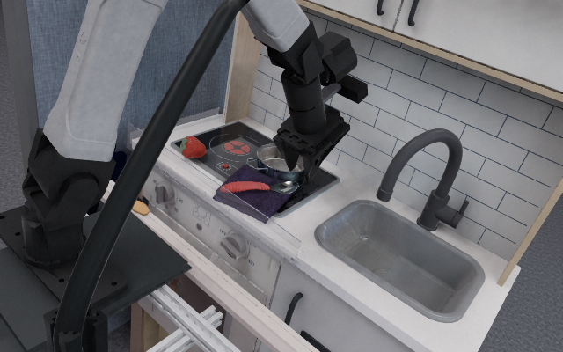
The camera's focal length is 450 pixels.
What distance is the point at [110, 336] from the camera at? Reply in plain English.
From where the picture was taken, the point at [110, 336] is about 1.206 m away.
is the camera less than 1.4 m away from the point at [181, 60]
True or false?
true
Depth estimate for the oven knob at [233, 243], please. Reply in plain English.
Seen from the camera, the oven knob at [233, 243] lies at a depth of 0.732 m.
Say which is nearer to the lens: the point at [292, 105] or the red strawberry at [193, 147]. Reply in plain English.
In this photo, of the point at [292, 105] and the red strawberry at [193, 147], the one closer to the camera is the point at [292, 105].
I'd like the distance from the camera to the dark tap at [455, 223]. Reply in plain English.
The dark tap at [455, 223] is at a depth of 0.740 m.
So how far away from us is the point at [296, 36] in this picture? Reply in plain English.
Measured from the camera, the point at [296, 36] is 0.576 m away.
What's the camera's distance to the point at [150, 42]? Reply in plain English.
In camera coordinates, the point at [150, 42] has a depth of 0.869 m.
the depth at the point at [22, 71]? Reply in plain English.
The z-distance from the camera to the point at [22, 71] is 0.707 m.
